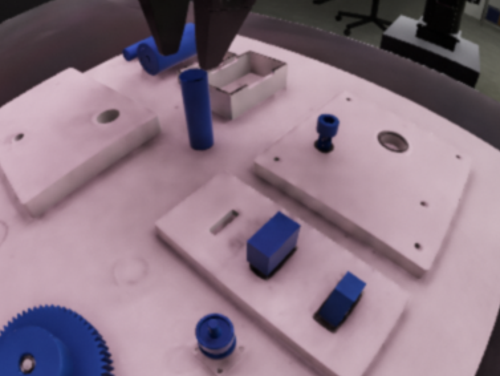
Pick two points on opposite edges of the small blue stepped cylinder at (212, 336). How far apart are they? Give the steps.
Physical size ~ 1.3 cm
Endpoints: (196, 336), (236, 336)
Size in pixels = 236 - 196 = 40 px
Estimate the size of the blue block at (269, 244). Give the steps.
Physical size ~ 2.5 cm
Endpoints: (251, 264), (293, 220)
Size in pixels = sqrt((293 - 251)**2 + (264 - 220)**2) = 61 px
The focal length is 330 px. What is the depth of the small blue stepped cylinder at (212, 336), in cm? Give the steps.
Depth = focal length * physical size / size in pixels = 330 * 1.3 / 40 = 10.7 cm
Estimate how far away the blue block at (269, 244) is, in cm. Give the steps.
Depth = focal length * physical size / size in pixels = 330 * 2.5 / 61 = 13.5 cm
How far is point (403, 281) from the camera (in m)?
0.137
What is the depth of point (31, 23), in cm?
53.0
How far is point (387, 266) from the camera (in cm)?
14.3
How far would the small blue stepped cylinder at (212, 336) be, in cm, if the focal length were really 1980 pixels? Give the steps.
Depth = focal length * physical size / size in pixels = 1980 * 1.3 / 40 = 64.3 cm
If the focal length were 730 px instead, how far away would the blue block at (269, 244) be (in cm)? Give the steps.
Depth = focal length * physical size / size in pixels = 730 * 2.5 / 61 = 29.9 cm
